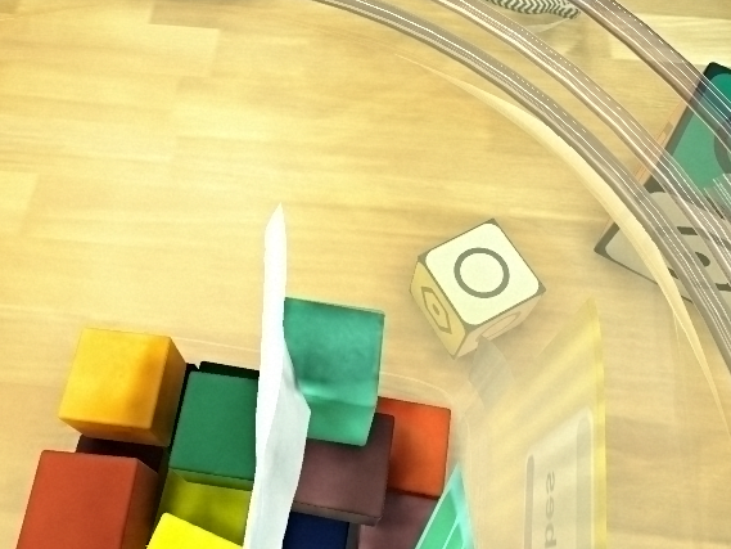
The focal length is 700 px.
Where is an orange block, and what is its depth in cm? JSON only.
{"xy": [131, 383], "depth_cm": 18.1}
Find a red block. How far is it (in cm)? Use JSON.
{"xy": [64, 516], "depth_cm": 16.7}
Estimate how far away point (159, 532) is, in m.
0.165
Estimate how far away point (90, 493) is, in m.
0.169
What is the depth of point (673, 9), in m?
0.312
